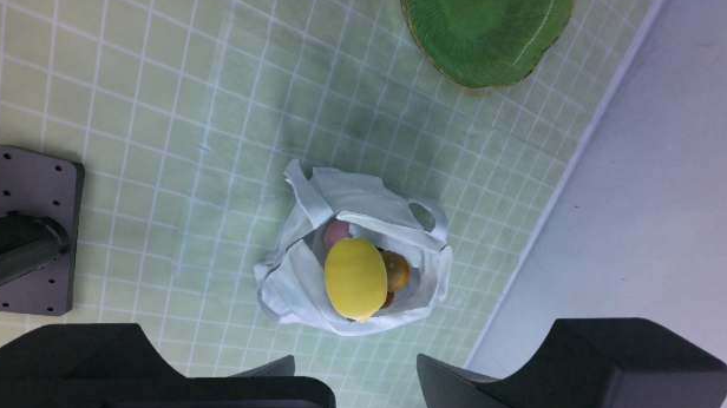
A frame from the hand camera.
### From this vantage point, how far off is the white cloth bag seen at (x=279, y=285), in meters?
0.240

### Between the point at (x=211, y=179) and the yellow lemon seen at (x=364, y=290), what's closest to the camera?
yellow lemon seen at (x=364, y=290)

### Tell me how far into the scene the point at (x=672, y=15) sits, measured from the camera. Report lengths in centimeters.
33.1

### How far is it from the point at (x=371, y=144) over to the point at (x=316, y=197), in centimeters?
13.9

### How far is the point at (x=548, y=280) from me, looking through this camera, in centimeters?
38.6

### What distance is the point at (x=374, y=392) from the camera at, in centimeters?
43.9

